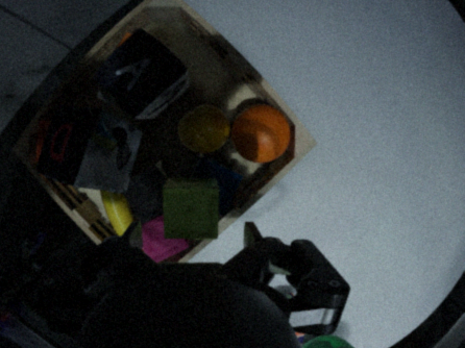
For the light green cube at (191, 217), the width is 0.05 meters.
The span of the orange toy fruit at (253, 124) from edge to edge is 0.07 meters.
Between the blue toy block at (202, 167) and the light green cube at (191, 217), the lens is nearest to the light green cube.
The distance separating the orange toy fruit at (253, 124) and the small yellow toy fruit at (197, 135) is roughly 0.06 meters.
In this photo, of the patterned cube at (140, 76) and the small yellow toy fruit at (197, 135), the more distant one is the small yellow toy fruit.
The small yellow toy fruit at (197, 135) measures 0.06 meters across.
